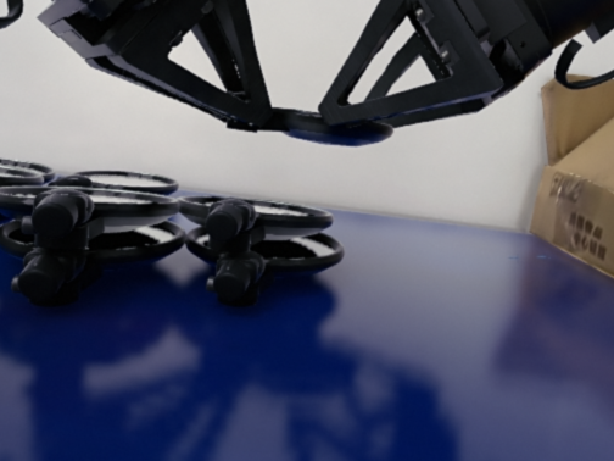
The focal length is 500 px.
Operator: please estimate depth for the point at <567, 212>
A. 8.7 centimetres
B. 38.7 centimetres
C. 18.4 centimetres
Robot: B
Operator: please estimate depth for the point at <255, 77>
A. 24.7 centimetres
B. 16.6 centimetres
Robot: A
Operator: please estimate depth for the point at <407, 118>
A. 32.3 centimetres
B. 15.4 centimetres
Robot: A
